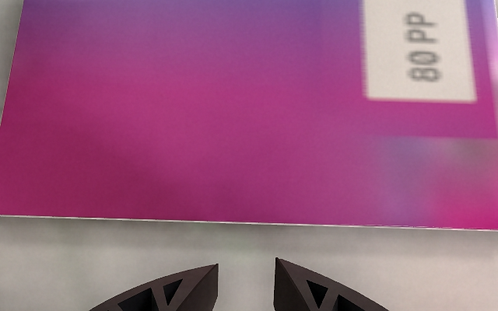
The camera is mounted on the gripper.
<question>In the wrist camera image, what side-to-side and up-down translation aligns the tool tip with the point at (70, 211), in centimetres? Number only. Count right and up as positive.</question>
<answer>[-6.3, 1.3]</answer>
<question>lateral delta fingertips to the point at (493, 47)
[centimetres] Number only. Count right as positive.</question>
<answer>10.0</answer>
<question>sideways offset the point at (473, 135) vs gripper
[centimetres] Number only. Use signs: + is right.</question>
<answer>8.7</answer>
<question>find the forward offset of the point at (473, 135) from the fingertips along the tool axis
[centimetres] Number only.</question>
<answer>4.0</answer>
